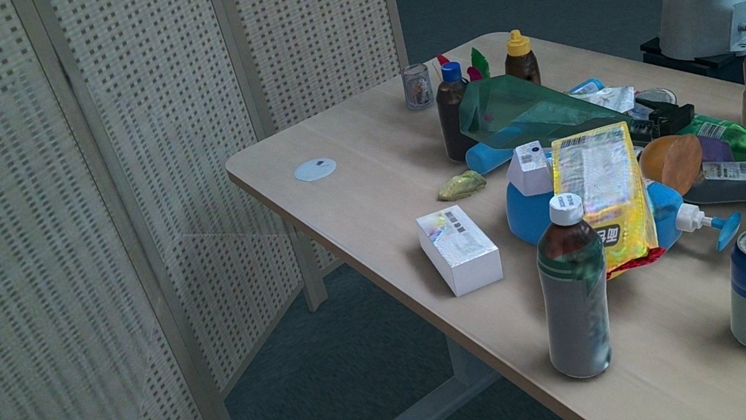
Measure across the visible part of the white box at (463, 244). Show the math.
True size ≈ 8.0 cm
Edges: (434, 265), (482, 231)
Size in pixels = √((482 - 434)² + (265 - 231)²) = 59 px
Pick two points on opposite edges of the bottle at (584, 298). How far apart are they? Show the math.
True size ≈ 6.0 cm
Edges: (544, 302), (606, 296)
Size in pixels = √((606 - 544)² + (302 - 296)²) = 62 px
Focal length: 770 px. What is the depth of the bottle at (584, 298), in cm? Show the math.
Depth = focal length × true size / size in pixels = 770 × 6.0 / 62 = 74.5 cm
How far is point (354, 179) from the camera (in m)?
1.277
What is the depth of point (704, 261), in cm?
91.7
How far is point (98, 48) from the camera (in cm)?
139.9
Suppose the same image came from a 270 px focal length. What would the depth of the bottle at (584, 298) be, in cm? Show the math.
Depth = focal length × true size / size in pixels = 270 × 6.0 / 62 = 26.1 cm
